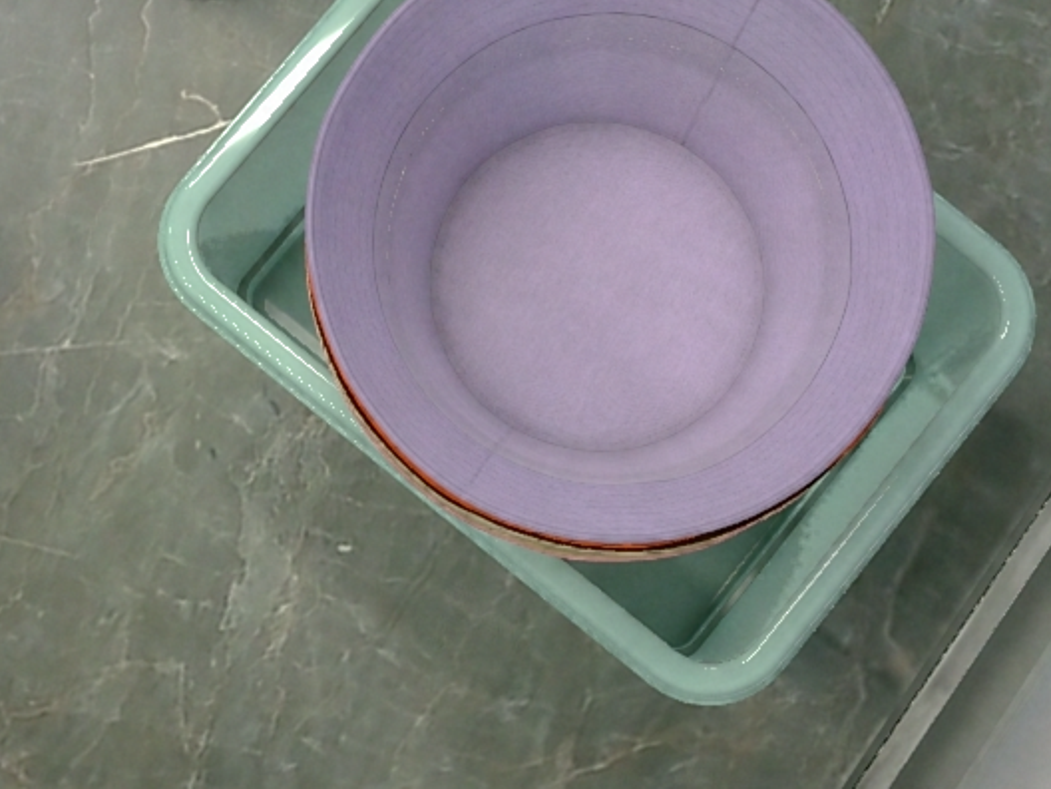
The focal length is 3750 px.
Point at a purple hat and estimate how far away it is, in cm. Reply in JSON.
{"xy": [608, 275], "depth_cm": 149.2}
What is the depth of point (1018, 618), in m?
1.68
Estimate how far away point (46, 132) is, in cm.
160.3
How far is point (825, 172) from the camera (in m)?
1.43
